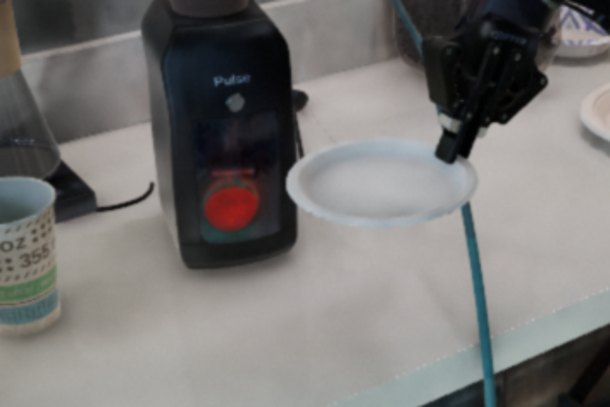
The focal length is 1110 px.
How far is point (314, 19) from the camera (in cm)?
138.2
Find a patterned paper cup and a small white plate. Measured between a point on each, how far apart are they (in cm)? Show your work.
Patterned paper cup: pixel (16, 261), depth ≈ 88.9 cm
Small white plate: pixel (386, 171), depth ≈ 94.0 cm
Difference across the image ≈ 30.8 cm
Depth difference = 94.0 - 88.9 = 5.1 cm
Straight-line distance = sqrt(difference across the image^2 + depth difference^2) = sqrt(30.8^2 + 5.1^2) = 31.2 cm
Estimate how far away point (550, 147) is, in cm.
123.0
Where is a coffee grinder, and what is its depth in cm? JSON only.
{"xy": [238, 95], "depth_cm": 93.3}
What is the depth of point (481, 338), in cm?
90.1
